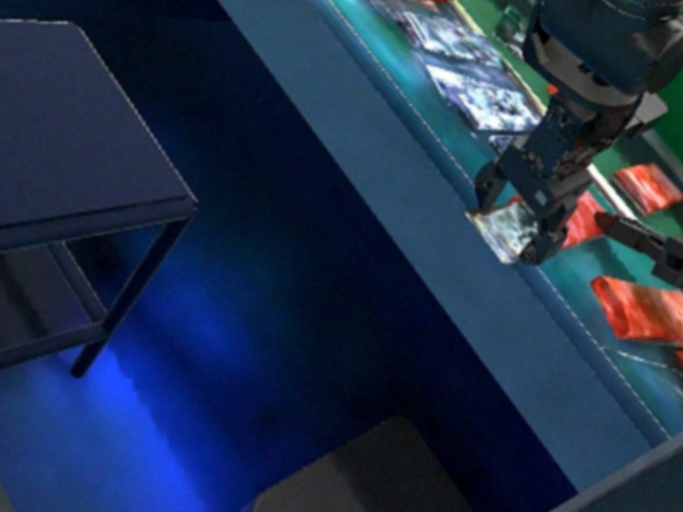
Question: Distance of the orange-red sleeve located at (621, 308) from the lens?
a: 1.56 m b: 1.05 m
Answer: b: 1.05 m

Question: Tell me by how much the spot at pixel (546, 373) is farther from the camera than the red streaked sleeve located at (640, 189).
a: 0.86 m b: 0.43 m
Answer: a: 0.86 m

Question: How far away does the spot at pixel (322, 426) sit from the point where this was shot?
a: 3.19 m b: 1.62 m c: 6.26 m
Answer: b: 1.62 m

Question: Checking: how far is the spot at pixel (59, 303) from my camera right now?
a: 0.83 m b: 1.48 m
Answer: b: 1.48 m

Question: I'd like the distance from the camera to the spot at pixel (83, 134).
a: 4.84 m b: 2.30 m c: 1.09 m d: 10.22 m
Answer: c: 1.09 m

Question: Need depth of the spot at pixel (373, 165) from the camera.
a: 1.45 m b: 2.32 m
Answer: b: 2.32 m

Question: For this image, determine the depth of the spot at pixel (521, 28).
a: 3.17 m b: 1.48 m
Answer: b: 1.48 m

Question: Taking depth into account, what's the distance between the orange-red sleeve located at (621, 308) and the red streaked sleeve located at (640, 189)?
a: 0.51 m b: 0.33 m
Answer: b: 0.33 m

